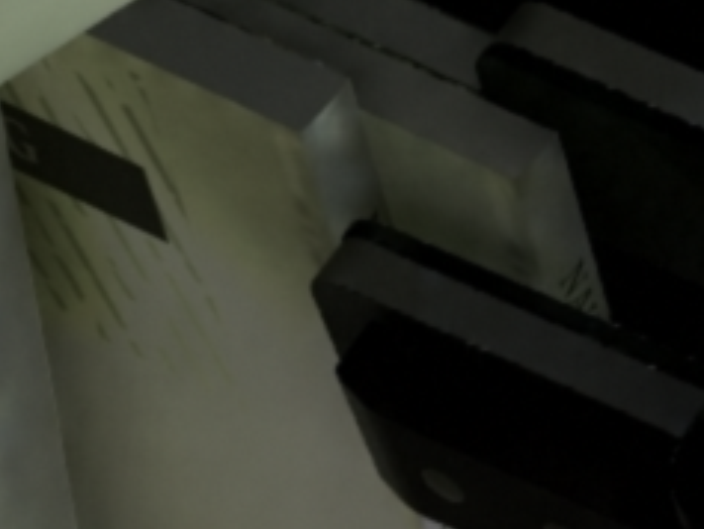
Is point (271, 111) less than 100 centimetres out from the lens?
(1) Yes
(2) No
(1)
Along the viewing direction, how far away is point (280, 381)?
(1) 33.6 centimetres
(2) 56.5 centimetres
(3) 11.9 centimetres
(4) 20.0 centimetres
(2)
Can you tell how far point (185, 322) is from the camera?
(1) 251.1 centimetres
(2) 119.4 centimetres
(3) 56.8 centimetres
(3)
What is the Euclidean distance between point (310, 230) and point (271, 111)?
(1) 5.1 centimetres
(2) 10.1 centimetres
(3) 1.3 centimetres
(4) 2.6 centimetres
(3)
does the camera sit more than 110 centimetres from point (628, 435)
(1) No
(2) Yes
(1)
Measure the straight-line distance from point (10, 164) to point (628, 435).
(1) 7.5 centimetres
(2) 15.3 centimetres
(1)
camera to point (310, 230) distance pls
(1) 54.0 centimetres
(2) 36.9 centimetres
(1)
How far is point (494, 387) from where the picture was taken?
(1) 51.1 centimetres
(2) 28.6 centimetres
(3) 9.0 centimetres
(4) 16.0 centimetres
(1)
